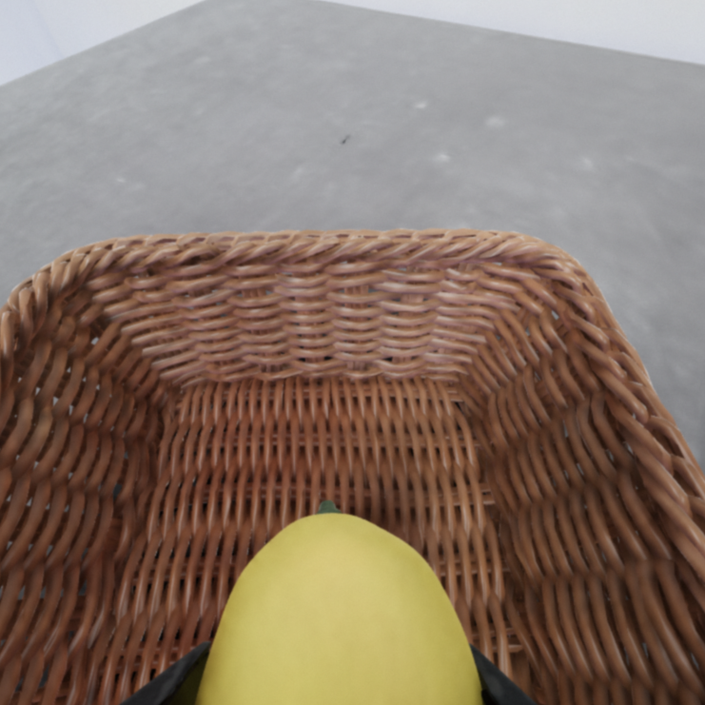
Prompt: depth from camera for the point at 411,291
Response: around 15 cm

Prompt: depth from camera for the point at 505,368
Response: around 14 cm

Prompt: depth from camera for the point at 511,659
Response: around 11 cm

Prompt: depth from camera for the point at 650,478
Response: around 9 cm

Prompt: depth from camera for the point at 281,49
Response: around 40 cm

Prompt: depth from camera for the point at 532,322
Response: around 14 cm

